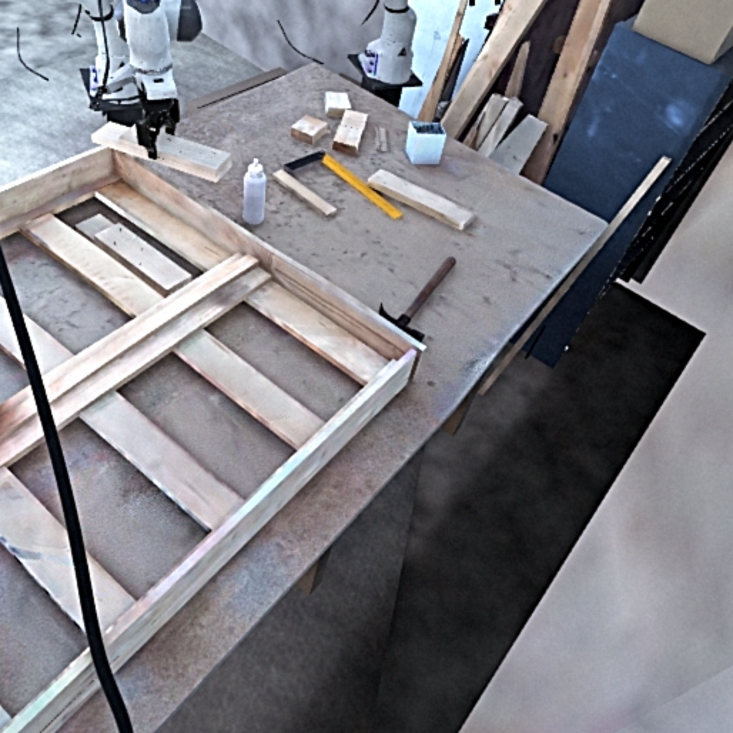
Depth of the narrow pale wooden strip at column 287, row 178 from the viewer, in m? -> 2.00
depth of the leaning short board at column 529, row 133
In m, please. -> 2.64
What distance separates the pale wooden board at column 419, row 203 from the camera, in m? -> 2.01
Quick one: the spot at column 241, row 569 or the spot at column 492, row 20, which is farther out from the camera? -> spot at column 492, row 20
How far from the camera would you say the black hose at column 12, row 298 is, in m? -> 1.13
For this image, determine the depth of the spot at column 298, row 395. In m, please. -> 1.50
need distance the spot at column 492, row 20 to the leaning short board at column 529, row 133
In m, please. -> 0.47
Which has the larger distance to the camera, the spot at column 598, row 164 or the spot at column 320, row 315? -> spot at column 598, row 164
